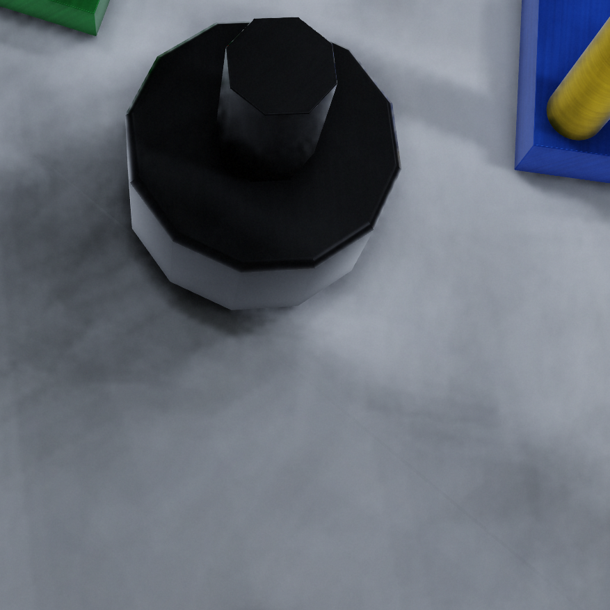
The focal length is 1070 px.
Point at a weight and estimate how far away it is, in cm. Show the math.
Position in the image: (246, 202)
Edge pixels: (128, 172), (399, 153)
Apparent size = √((399 - 128)² + (172 - 153)²) = 272 px
Real size ≈ 5.8 cm
Depth = focal length · real size / apparent size = 1070 · 5.8 / 272 = 22.8 cm
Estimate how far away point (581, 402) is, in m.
0.25
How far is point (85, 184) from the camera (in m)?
0.25
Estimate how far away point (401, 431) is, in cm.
24.4
